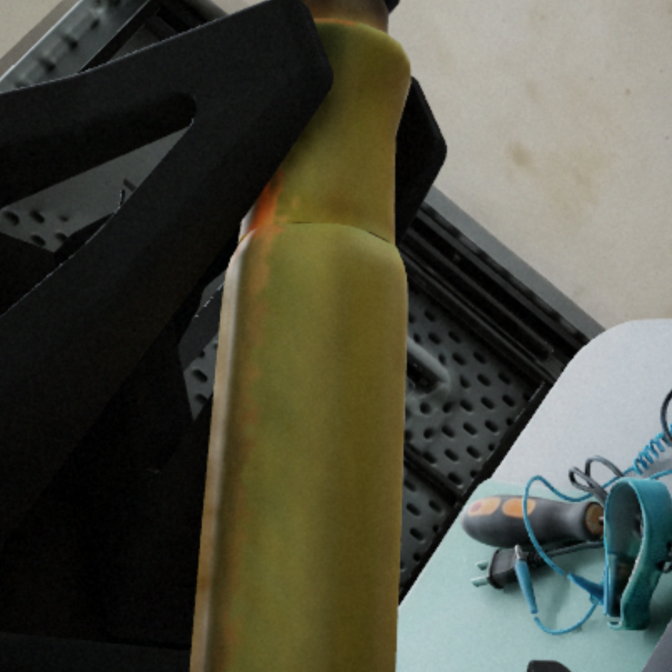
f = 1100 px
Pixel <317, 631> and pixel <659, 647>: which one is nearer to the camera? Pixel <317, 631>
Which of the two, pixel <60, 421> or pixel <190, 447>, is further from the camera? Pixel <190, 447>
Looking at this photo, what's the depth of pixel <147, 292>? Report lengths in inches. 4.6 inches
Quick check: how far is pixel <190, 447> from pixel <154, 157>? Report lengths in inches. 53.0 inches
